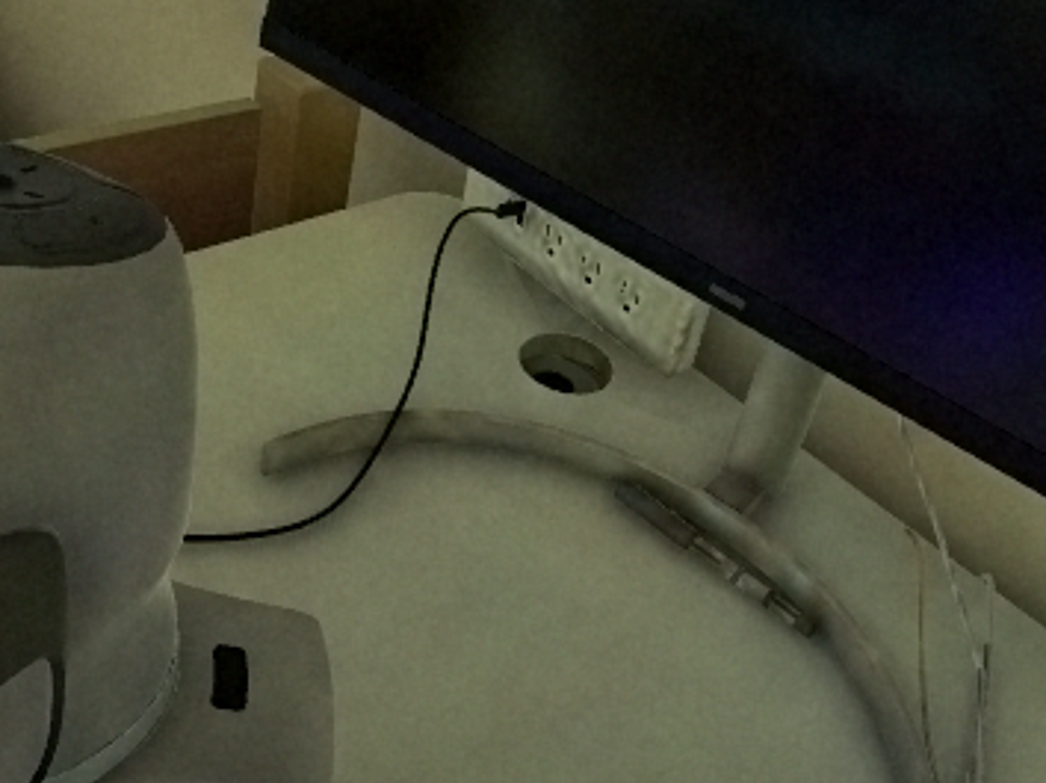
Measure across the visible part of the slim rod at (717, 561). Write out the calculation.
Physical size ~ 13.9 cm
Edge pixels: (617, 484), (814, 635)
Apparent size = sqrt((814 - 617)**2 + (635 - 484)**2) = 248 px
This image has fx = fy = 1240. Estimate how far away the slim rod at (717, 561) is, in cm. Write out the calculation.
Depth = focal length * physical size / apparent size = 1240 * 13.9 / 248 = 69.5 cm
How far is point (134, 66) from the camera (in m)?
1.335
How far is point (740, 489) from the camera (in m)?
0.741
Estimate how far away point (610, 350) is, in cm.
85.4
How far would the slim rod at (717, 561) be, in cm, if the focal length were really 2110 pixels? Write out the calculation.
Depth = focal length * physical size / apparent size = 2110 * 13.9 / 248 = 118.3 cm
